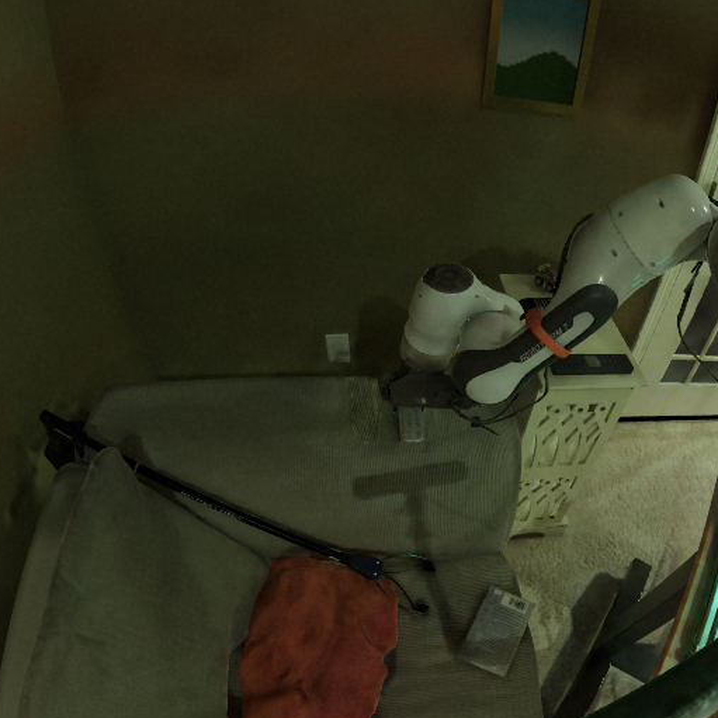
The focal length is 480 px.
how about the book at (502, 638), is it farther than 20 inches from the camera yes
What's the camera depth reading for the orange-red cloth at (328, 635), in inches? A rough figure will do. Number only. 30
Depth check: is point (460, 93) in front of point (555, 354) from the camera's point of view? no
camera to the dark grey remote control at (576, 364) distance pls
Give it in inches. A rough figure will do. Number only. 36
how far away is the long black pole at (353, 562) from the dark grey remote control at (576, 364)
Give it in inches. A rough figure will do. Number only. 24
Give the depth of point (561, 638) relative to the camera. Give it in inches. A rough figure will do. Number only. 45
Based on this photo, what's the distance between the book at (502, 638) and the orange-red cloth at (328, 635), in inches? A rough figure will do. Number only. 14
